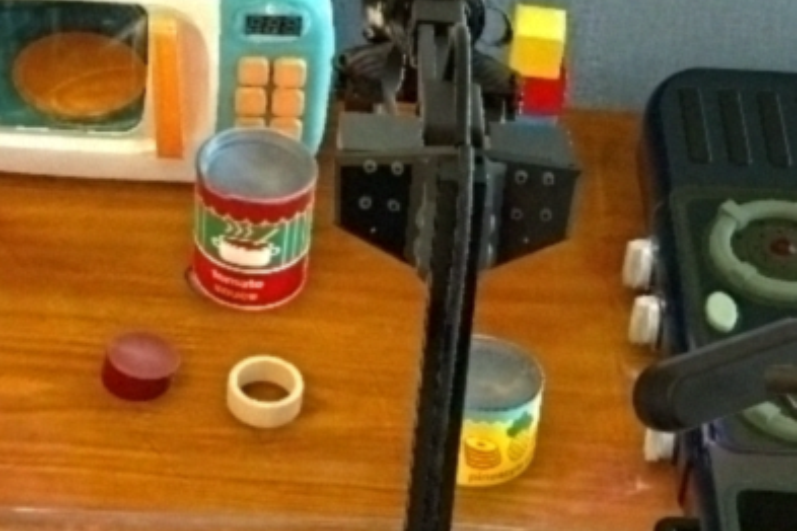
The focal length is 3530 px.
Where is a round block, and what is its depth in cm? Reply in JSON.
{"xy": [126, 367], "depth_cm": 193.5}
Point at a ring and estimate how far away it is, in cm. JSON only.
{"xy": [248, 373], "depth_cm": 195.2}
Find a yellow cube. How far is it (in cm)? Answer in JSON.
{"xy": [546, 43], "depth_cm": 202.9}
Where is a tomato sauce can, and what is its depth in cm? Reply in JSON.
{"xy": [246, 205], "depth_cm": 195.7}
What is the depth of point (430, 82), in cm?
159.5
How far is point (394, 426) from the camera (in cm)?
194.0
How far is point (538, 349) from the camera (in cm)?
199.7
